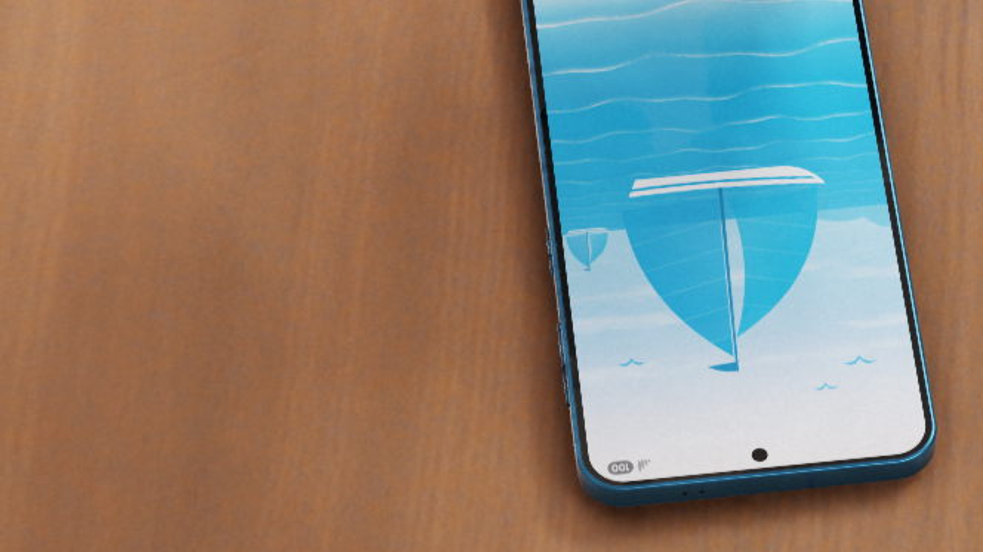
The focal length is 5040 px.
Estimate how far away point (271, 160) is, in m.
1.115
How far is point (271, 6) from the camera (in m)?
1.142
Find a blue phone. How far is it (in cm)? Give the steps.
Location: (736, 247)
Edges: (546, 214), (892, 173)
Size in the image = sqrt((892 - 546)^2 + (214 - 173)^2) = 348 px
True size: about 7.6 cm
Distance from the camera = focal length * true size / size in the image = 5040 * 7.6 / 348 = 110.1 cm
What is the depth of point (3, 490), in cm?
106.2
